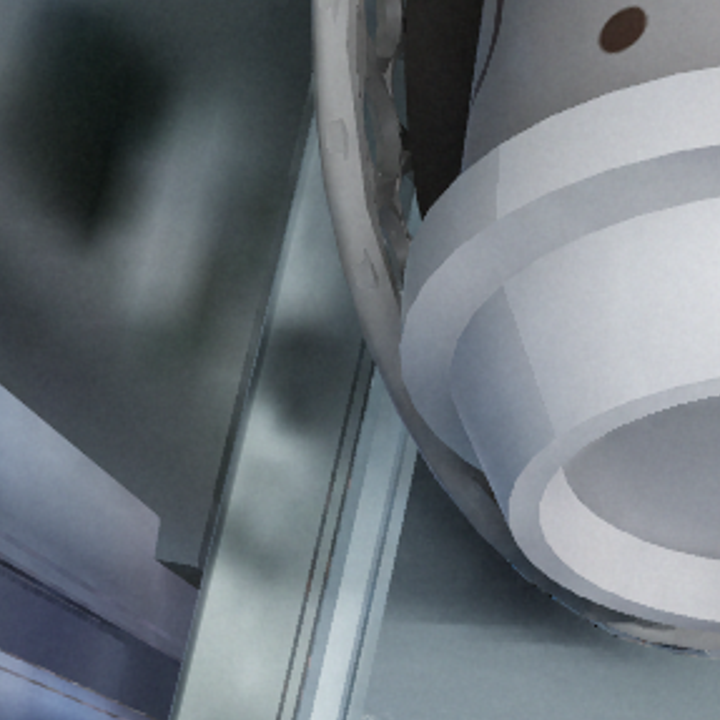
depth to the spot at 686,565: 23.8 centimeters.
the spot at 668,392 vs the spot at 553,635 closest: The spot at 668,392.
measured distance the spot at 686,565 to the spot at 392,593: 8.9 centimeters.
